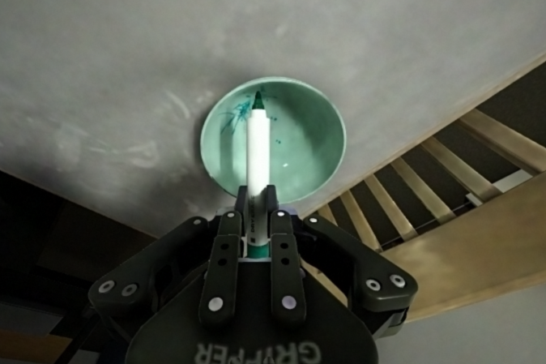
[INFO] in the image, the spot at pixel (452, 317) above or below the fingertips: below
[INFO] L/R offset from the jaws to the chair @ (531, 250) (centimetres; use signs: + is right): 34.3
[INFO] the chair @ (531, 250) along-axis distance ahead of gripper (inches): 2.1
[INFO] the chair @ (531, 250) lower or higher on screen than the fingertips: lower
